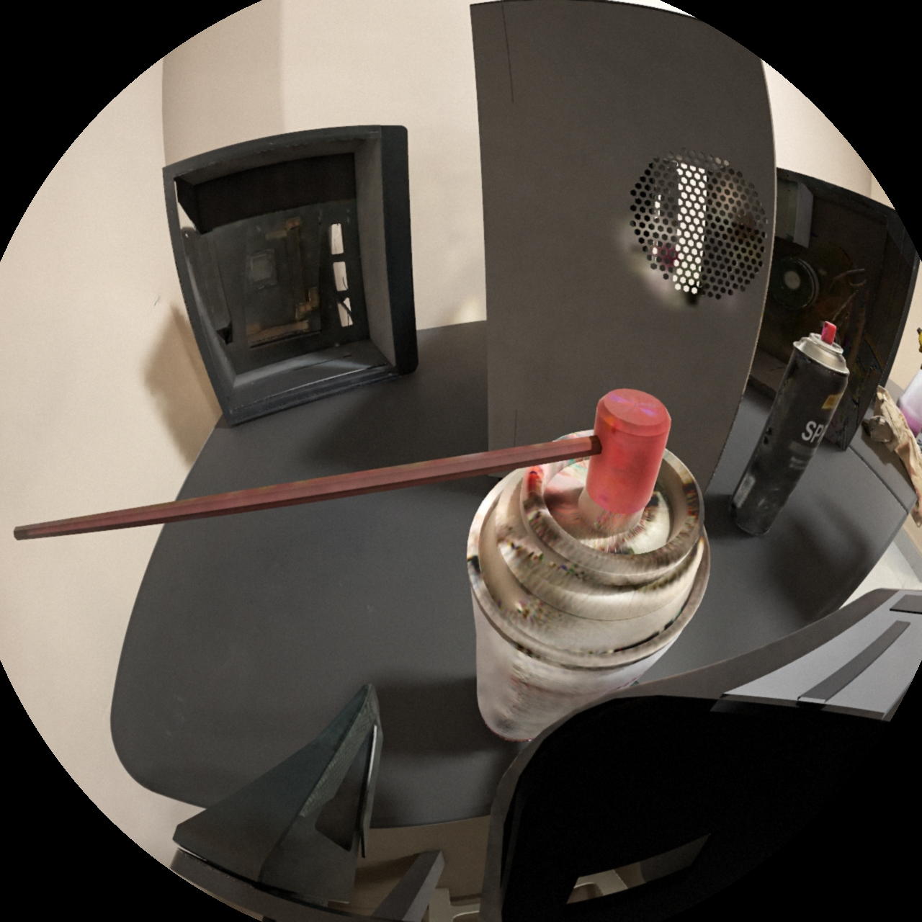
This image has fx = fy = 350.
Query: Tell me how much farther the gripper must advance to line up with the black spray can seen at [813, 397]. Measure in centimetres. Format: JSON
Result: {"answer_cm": 8.2}
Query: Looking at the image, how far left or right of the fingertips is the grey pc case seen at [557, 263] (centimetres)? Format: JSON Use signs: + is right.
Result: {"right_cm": 4.3}
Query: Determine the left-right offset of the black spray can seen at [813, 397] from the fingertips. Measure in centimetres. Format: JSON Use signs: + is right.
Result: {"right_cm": 22.9}
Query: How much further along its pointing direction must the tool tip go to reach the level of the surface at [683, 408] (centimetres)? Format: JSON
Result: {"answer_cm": 12.6}
